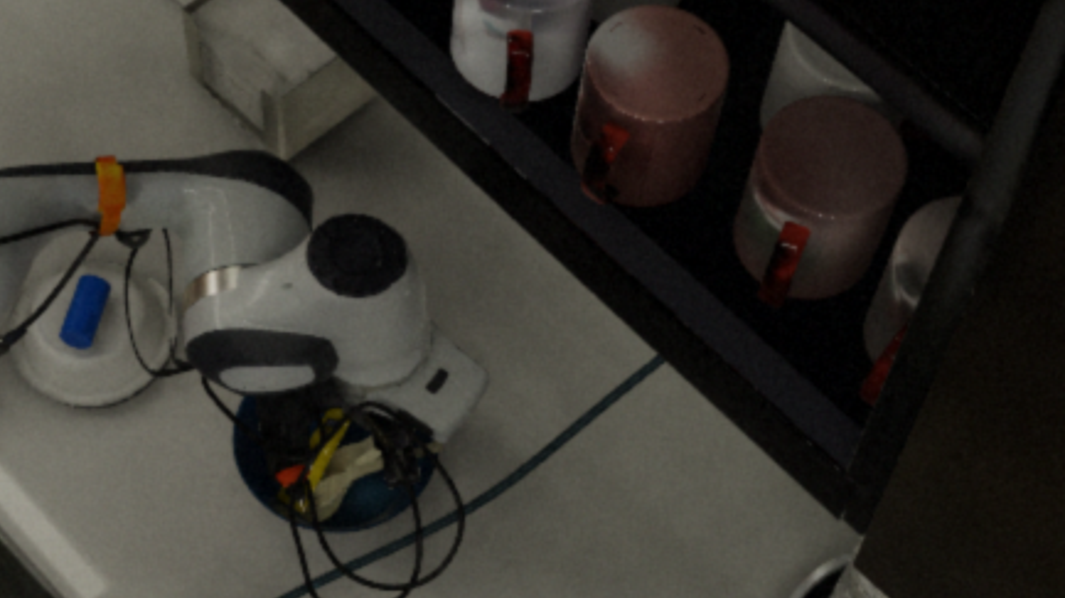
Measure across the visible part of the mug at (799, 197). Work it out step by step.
Physical size ≈ 8.0 cm
Opposite edges: (747, 180), (885, 226)
Size in the image = √((885 − 747)² + (226 − 180)²) = 145 px
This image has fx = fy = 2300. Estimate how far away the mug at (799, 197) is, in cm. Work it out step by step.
Depth = focal length × physical size / size in the image = 2300 × 8.0 / 145 = 126.9 cm
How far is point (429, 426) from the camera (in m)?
1.73
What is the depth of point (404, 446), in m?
1.83
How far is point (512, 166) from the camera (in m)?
1.39
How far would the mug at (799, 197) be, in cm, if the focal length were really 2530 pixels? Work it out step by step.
Depth = focal length × physical size / size in the image = 2530 × 8.0 / 145 = 139.6 cm
